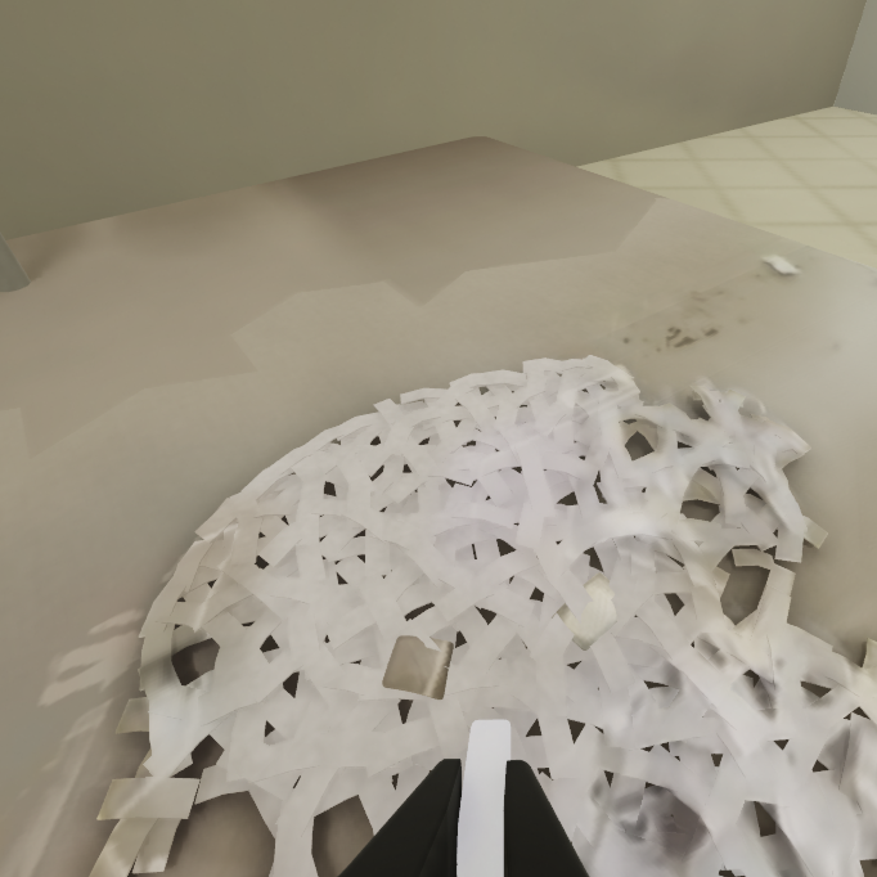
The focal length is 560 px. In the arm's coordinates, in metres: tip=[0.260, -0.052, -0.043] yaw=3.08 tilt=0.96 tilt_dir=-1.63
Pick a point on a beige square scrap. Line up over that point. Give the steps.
Beige square scrap: at (408, 673)
Spot straight below the gripper: (491, 844)
Gap right in the image ~ -0.018 m
Gap up in the image ~ 0.027 m
Image right, in the arm's axes = (cos(yaw), sin(yaw)) = (cos(3.08), sin(3.08)) = (-0.998, 0.062)
Image up, in the arm's axes = (-sin(yaw), cos(yaw)) = (-0.062, -0.998)
Move = gap right * image right + gap up * image up = -0.018 * (-0.998, 0.062) + 0.027 * (-0.062, -0.998) = (0.016, -0.028) m
New position = tip + move = (0.260, -0.052) + (0.016, -0.028) = (0.276, -0.080) m
Length of the move = sqrt(0.016**2 + (-0.028)**2) = 0.032 m
Lined up before the move (within 0.02 m)? 0.032 >= 0.02, so no
